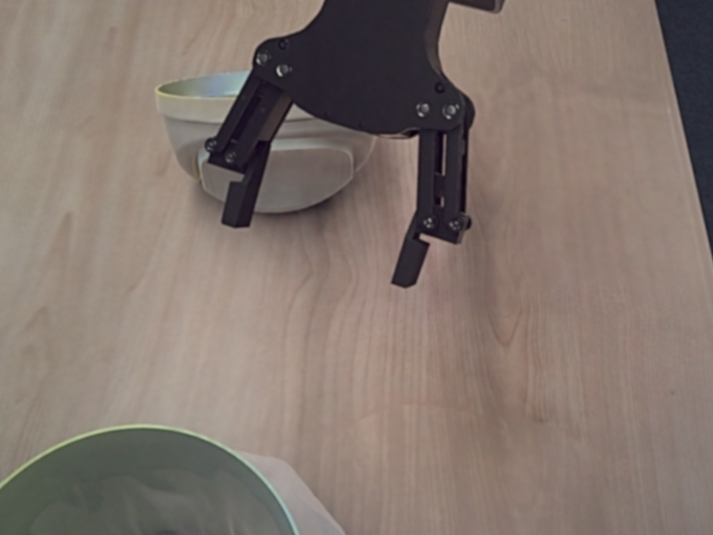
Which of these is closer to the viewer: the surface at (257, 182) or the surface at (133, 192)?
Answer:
the surface at (257, 182)
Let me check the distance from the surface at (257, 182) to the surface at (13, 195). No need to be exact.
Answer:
10 inches
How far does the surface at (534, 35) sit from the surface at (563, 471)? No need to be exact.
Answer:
14 inches
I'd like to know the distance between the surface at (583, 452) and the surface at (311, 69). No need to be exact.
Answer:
10 inches
